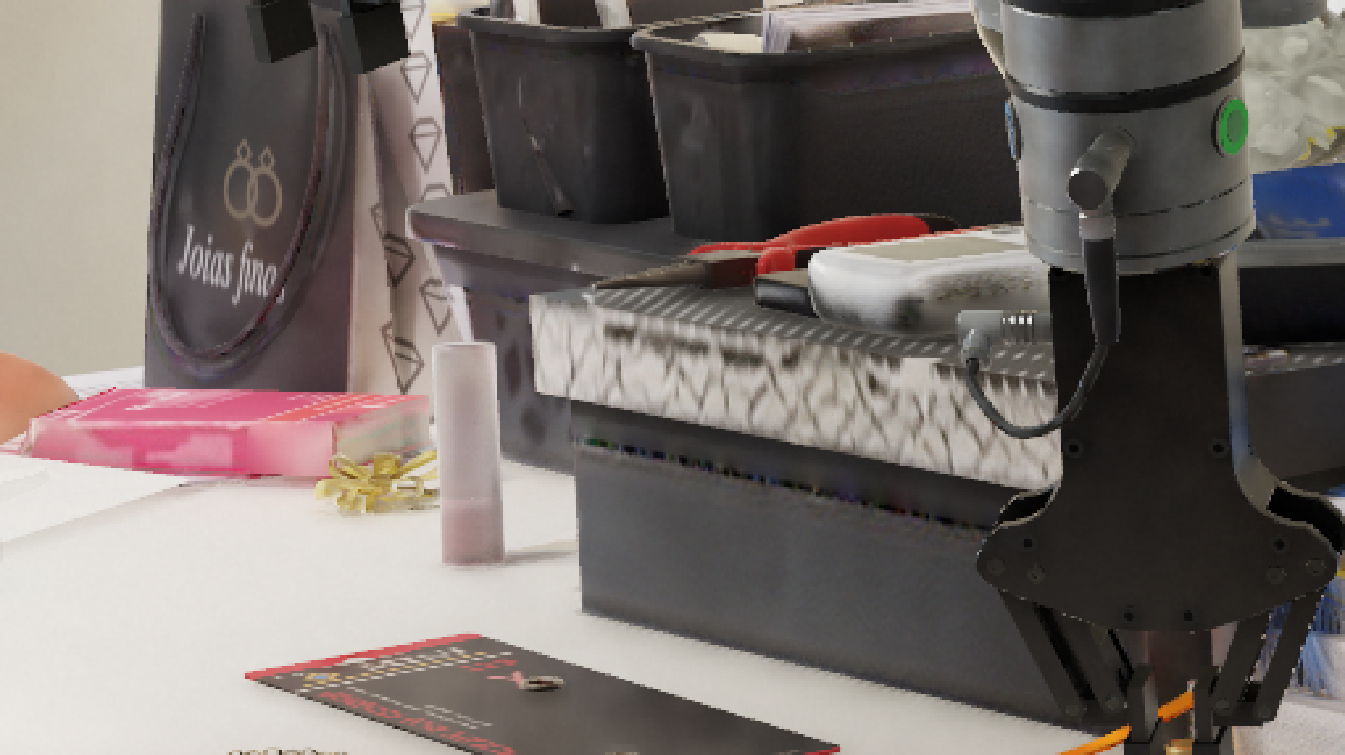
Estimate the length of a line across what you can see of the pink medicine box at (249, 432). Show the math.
Physical size ~ 13.1 cm
Endpoints: (29, 426), (431, 437)
Size in pixels = sqrt((431 - 29)**2 + (437 - 426)**2) = 402 px
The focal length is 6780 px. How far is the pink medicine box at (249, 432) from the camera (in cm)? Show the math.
Depth = focal length * physical size / size in pixels = 6780 * 13.1 / 402 = 220.9 cm
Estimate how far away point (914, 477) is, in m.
1.83
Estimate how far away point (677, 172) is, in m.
2.09
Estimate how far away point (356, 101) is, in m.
2.22
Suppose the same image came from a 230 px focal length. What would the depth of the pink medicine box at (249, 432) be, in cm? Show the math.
Depth = focal length * physical size / size in pixels = 230 * 13.1 / 402 = 7.5 cm
